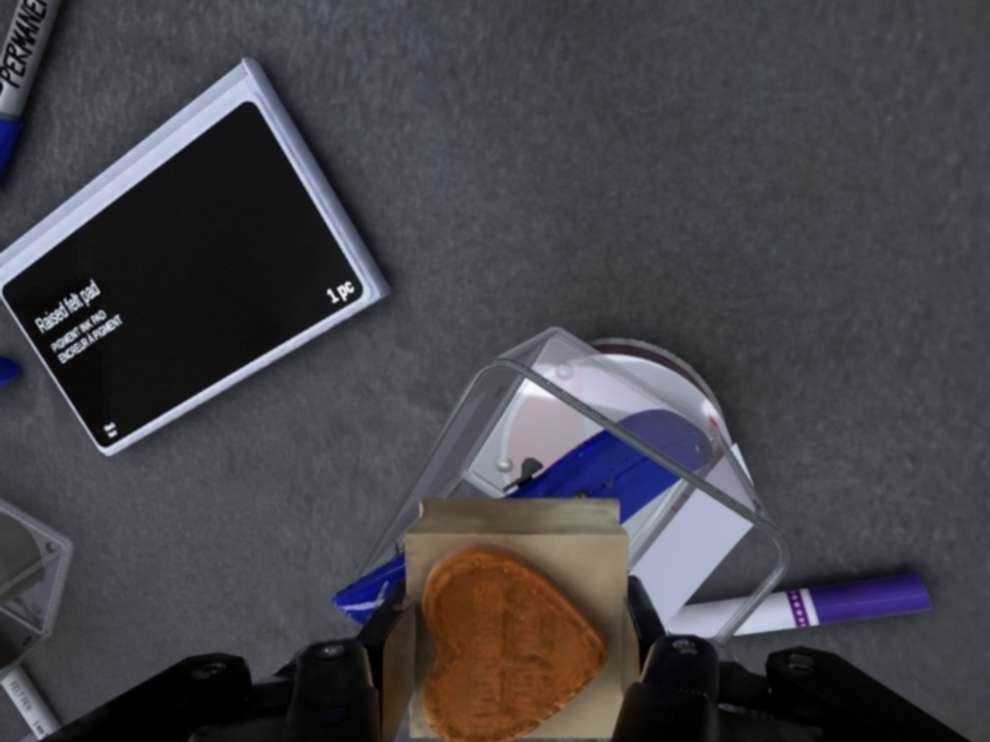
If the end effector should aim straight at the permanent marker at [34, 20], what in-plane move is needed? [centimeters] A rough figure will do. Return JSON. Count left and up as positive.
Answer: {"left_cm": 24, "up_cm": 23}
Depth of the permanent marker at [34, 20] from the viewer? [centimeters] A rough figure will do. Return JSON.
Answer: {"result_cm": 27}
